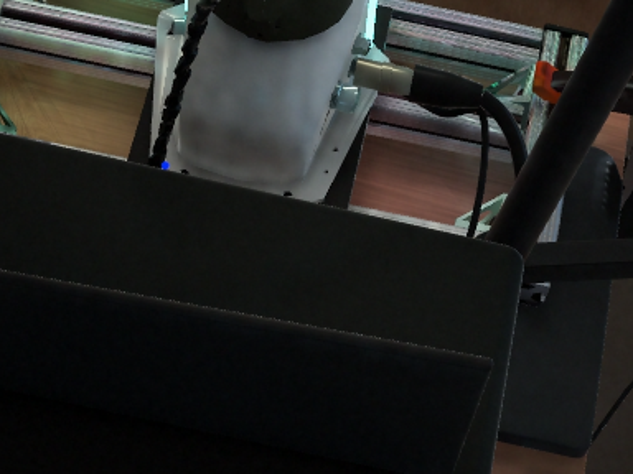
Query: Of the two, the point at (75, 25) and the point at (332, 290), which one is farther back?
Result: the point at (75, 25)
Query: For this photo, is the point at (315, 334) or the point at (312, 223) closer to the camera?
Result: the point at (315, 334)
Query: Of the point at (518, 135) and the point at (101, 295), which one is farther from the camera?
Result: the point at (518, 135)
Query: Can you measure the point at (75, 25) to the point at (518, 135)? A rough figure will do.
Result: 0.4 m
Query: Guess how far the point at (210, 423) is from the lens. A rough figure will do.
Result: 1.2 m
Query: I want to know how far the point at (332, 290) is from the point at (315, 334). A rough figure will do.
Result: 0.2 m
